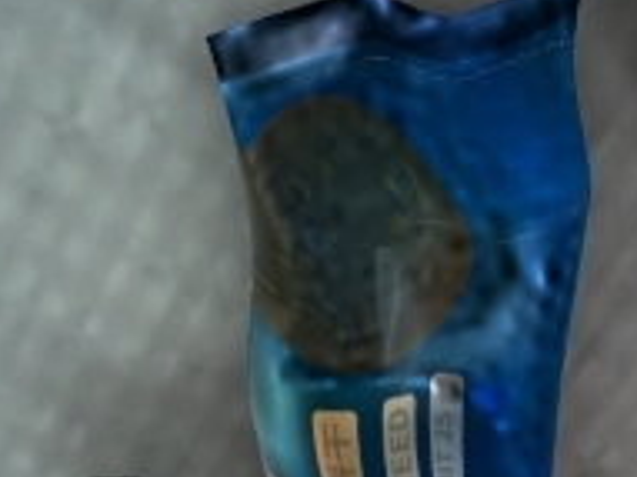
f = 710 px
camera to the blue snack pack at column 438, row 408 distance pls 10.6 centimetres
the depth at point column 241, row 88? 11.8 centimetres
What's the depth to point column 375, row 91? 11.3 centimetres
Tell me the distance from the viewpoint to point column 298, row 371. 11.3 centimetres
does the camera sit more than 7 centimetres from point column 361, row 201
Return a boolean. true
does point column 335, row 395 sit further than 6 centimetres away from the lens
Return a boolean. true
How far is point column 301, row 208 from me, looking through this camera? 10.8 centimetres
